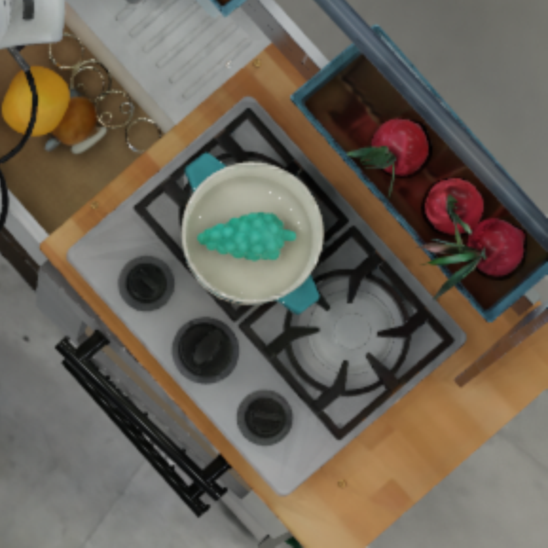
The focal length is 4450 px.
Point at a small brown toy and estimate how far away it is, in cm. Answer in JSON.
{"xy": [80, 129], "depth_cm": 404.9}
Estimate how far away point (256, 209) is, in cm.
394.3
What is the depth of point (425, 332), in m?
3.955
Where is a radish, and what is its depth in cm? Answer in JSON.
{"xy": [488, 253], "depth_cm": 380.8}
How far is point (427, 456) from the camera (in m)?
3.957
